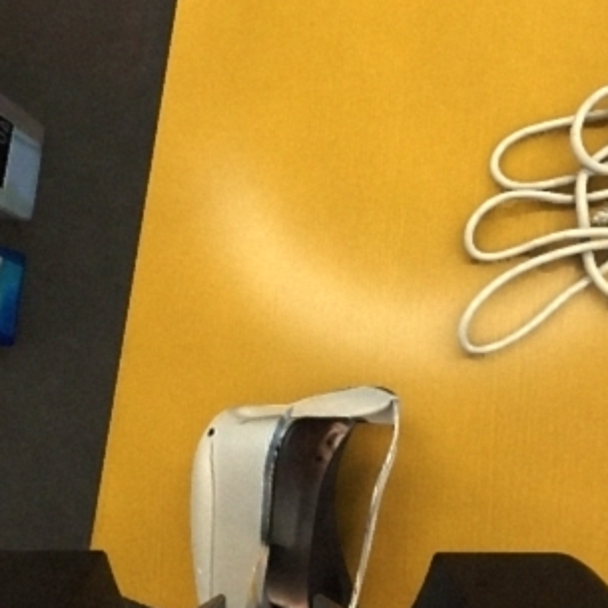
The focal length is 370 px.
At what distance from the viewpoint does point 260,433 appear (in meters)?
0.216

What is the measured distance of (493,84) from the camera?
358 millimetres

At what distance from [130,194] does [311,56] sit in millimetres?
1484

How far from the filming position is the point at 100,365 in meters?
1.506

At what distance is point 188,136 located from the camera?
41.8 cm

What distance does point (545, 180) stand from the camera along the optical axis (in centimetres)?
32.9

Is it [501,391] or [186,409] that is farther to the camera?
[186,409]

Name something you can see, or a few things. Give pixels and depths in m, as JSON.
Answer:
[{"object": "headset", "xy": [244, 531], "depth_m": 0.200}]

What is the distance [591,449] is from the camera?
270 mm

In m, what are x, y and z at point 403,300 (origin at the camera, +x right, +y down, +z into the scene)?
(0.082, 0.009, 0.328)

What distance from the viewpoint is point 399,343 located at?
1.048ft

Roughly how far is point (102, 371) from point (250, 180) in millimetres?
1446

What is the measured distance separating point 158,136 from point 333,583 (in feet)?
1.514

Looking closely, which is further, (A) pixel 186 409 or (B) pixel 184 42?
(B) pixel 184 42

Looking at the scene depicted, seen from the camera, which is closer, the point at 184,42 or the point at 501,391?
the point at 501,391

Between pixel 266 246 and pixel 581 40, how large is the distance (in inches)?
11.42

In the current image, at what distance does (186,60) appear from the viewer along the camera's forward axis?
43.9 centimetres

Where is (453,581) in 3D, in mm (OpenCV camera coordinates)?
(17, 34, 38)
